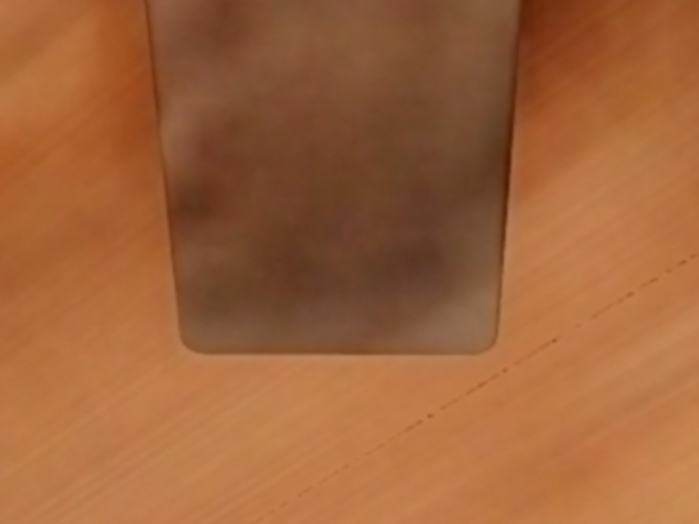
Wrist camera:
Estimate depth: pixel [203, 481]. About 308 millimeters from the camera.
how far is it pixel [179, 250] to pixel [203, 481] That's roughly 95 millimeters.
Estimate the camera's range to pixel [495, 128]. 211 millimeters, roughly.
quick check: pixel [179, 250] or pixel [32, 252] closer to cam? It's pixel [179, 250].
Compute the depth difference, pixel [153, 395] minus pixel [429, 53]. Roughly 89 millimeters.
